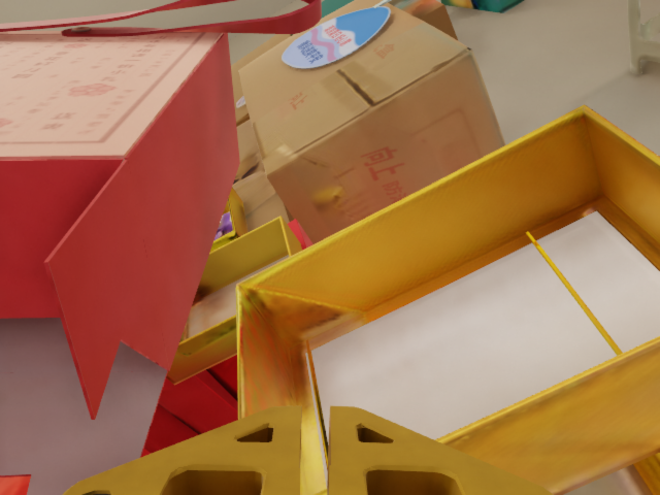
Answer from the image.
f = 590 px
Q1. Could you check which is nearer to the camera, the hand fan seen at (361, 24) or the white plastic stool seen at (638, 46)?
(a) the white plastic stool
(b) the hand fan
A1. b

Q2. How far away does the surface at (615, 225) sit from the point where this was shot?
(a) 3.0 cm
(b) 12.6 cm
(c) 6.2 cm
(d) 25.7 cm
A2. d

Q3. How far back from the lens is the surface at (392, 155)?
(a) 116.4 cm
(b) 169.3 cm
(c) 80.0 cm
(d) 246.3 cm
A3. c

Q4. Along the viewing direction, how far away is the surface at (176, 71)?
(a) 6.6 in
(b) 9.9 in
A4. a

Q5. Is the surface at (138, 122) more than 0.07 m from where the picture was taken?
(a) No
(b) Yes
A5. b

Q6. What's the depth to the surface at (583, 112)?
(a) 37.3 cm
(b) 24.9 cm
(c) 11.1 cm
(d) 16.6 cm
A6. b

